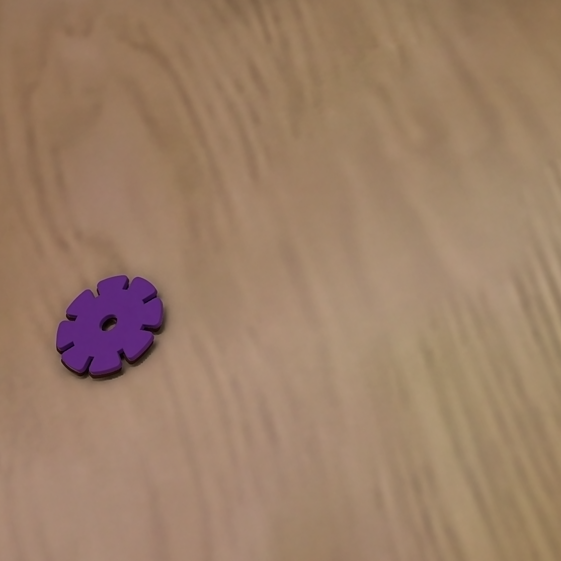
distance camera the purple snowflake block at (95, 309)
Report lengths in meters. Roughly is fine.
0.55 meters
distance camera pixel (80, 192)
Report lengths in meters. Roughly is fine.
0.59 meters
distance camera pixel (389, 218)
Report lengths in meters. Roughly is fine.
0.53 meters
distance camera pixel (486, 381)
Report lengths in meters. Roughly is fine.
0.49 meters
